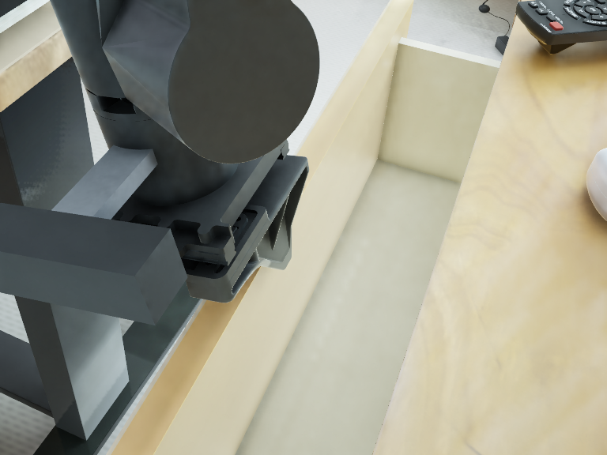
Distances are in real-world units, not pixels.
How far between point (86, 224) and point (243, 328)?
168 millimetres

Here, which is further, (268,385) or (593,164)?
(268,385)

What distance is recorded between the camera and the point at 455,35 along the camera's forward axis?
2.065 m

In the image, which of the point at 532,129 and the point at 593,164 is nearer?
the point at 593,164

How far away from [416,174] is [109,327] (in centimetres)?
45.5

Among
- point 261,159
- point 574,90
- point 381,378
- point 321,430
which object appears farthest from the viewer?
point 381,378

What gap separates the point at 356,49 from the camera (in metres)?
1.975

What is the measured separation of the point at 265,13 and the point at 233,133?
4.0cm

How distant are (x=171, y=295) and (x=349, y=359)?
322mm

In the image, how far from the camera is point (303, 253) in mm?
515

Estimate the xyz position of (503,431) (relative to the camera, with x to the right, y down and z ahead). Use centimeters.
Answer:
(8.3, 8.4, 29.1)

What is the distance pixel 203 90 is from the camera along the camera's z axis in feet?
0.715

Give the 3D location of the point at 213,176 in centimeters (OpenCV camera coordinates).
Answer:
(-4.0, -2.3, 31.8)

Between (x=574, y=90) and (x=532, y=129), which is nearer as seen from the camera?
(x=532, y=129)

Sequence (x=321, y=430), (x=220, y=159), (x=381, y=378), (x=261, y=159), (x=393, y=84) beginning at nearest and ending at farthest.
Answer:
(x=220, y=159)
(x=261, y=159)
(x=321, y=430)
(x=381, y=378)
(x=393, y=84)

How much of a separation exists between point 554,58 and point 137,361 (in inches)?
30.75

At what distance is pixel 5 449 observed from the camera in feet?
3.540

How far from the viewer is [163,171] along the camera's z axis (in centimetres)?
30.6

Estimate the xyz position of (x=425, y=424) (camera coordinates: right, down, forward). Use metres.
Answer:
(0.050, 0.081, 0.291)

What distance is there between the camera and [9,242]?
0.863 ft

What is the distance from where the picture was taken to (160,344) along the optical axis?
1.095 meters

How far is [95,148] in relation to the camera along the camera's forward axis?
5.247 ft

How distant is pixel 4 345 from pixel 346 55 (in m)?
1.242
